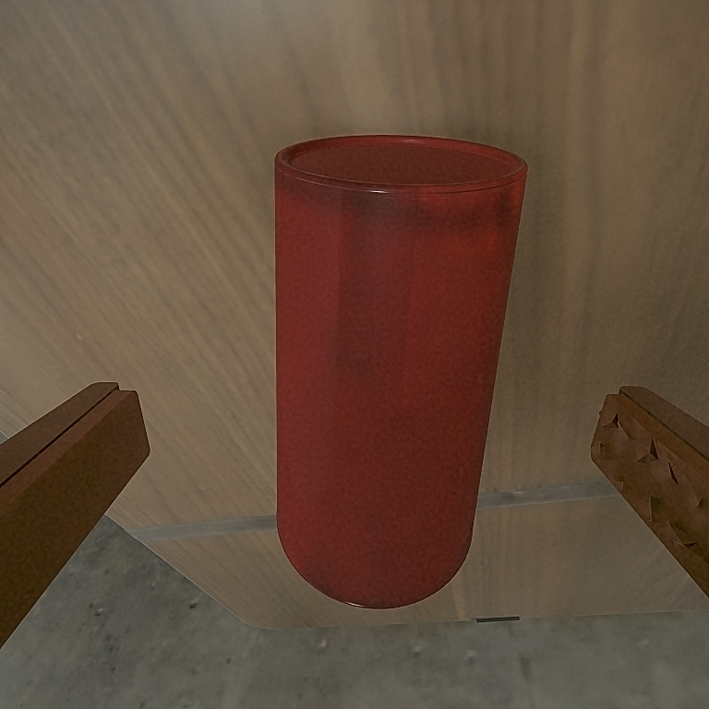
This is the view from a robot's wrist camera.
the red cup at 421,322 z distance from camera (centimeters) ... 8.5
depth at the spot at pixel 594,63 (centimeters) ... 10.4
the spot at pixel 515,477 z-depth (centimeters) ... 23.0
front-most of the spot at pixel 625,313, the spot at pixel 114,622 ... spot at pixel 625,313
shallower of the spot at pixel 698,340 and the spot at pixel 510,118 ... spot at pixel 510,118
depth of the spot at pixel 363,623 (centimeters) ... 40.8
